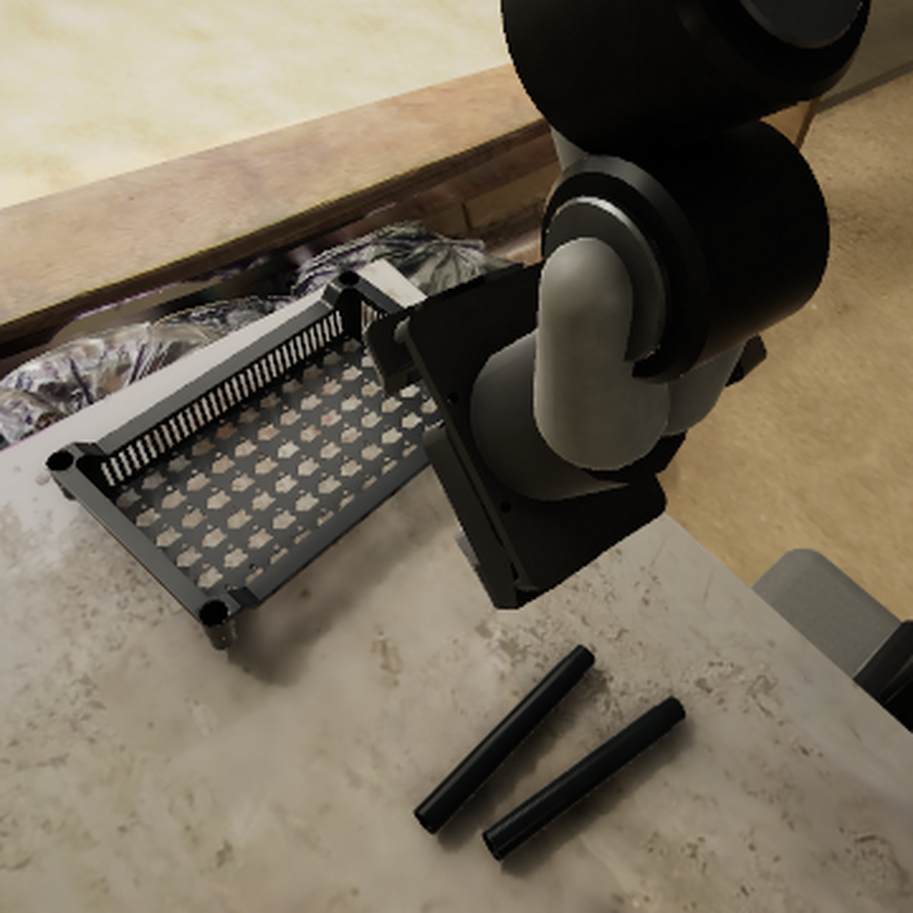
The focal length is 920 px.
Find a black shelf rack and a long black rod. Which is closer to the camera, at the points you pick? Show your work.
Black shelf rack: at (347, 292), depth ≈ 70.0 cm
Long black rod: at (517, 727), depth ≈ 52.7 cm
Comparison: 52.7 < 70.0
Closer: long black rod
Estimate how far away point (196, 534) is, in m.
0.600
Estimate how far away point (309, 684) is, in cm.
54.8
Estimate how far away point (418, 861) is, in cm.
49.4
